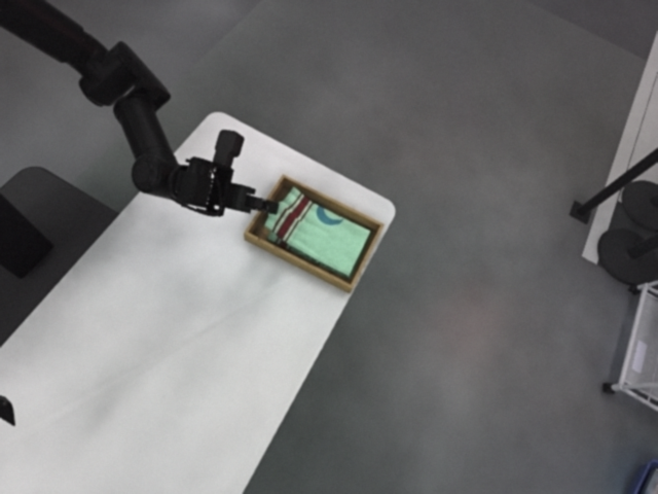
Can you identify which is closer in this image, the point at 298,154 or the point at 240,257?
the point at 240,257

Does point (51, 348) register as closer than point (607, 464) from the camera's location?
Yes

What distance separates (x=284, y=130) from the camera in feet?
7.448

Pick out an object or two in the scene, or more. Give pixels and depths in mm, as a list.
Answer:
- hand towel [314,237]: 1137 mm
- wooden container [283,186]: 1212 mm
- rack [645,376]: 1899 mm
- post [635,261]: 2182 mm

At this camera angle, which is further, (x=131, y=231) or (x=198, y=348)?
(x=131, y=231)

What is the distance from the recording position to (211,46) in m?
2.430

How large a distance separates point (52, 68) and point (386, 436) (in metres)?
2.316

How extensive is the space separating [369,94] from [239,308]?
1744mm

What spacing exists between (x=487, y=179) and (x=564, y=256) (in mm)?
529

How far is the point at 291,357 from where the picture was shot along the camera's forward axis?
103.2cm

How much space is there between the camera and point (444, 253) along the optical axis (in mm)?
2106

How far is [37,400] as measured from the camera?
93.0 cm

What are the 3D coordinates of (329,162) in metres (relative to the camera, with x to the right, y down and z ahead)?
(0.003, -0.419, 2.229)

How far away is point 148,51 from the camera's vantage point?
2.357 m

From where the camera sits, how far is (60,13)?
842 mm

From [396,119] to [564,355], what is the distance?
4.591ft

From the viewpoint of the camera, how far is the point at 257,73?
2.397 metres

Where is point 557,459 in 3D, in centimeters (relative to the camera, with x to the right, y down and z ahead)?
(91.0, 84.5, 179.5)
